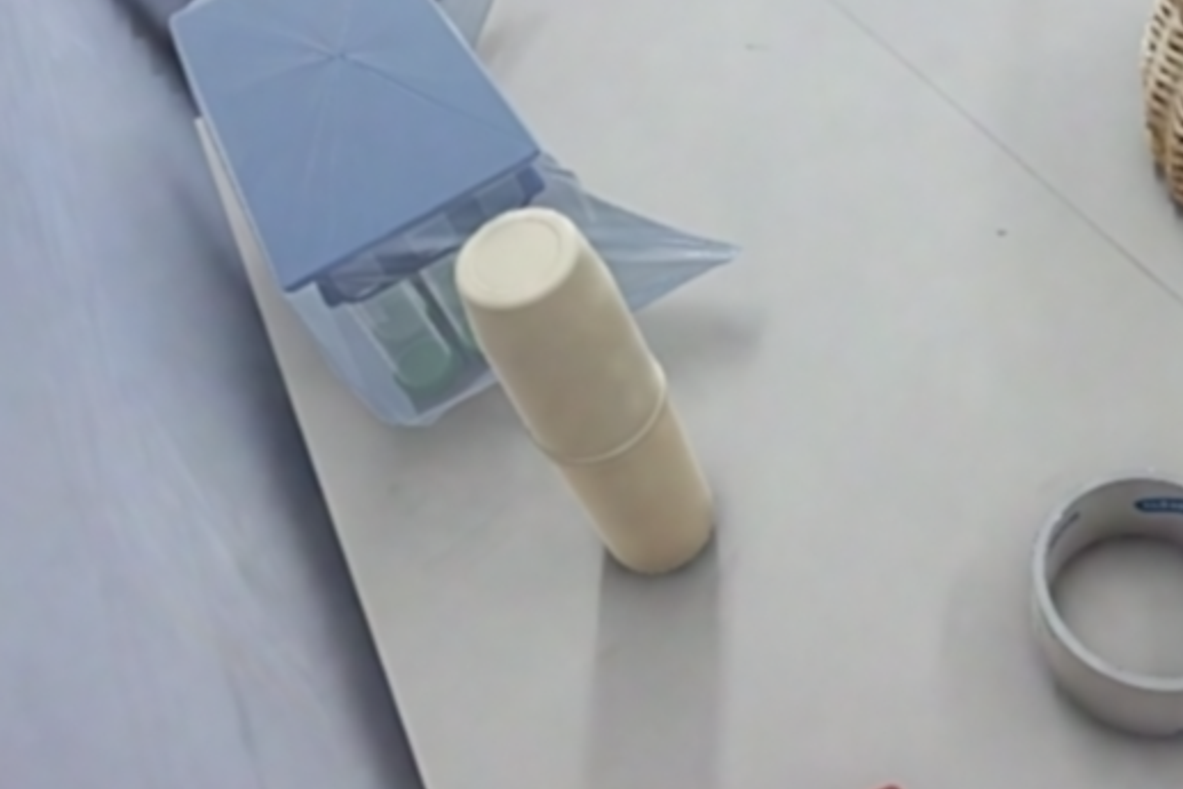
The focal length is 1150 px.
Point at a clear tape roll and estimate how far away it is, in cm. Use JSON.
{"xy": [1124, 508], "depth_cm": 46.9}
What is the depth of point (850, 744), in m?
0.451
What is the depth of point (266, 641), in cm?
46.9
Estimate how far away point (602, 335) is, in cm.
39.8
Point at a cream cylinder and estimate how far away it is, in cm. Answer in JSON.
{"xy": [667, 515], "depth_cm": 48.1}
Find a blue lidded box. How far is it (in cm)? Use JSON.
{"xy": [323, 147], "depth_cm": 53.5}
